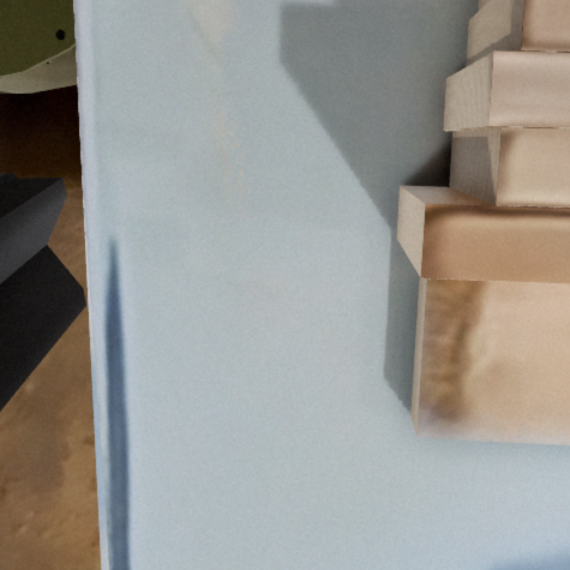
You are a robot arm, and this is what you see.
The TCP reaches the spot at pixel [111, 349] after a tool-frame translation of 8.4 cm left, 9.0 cm down and 9.8 cm forward.
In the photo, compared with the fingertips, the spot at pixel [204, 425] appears lower.
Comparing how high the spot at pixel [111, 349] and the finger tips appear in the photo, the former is lower.
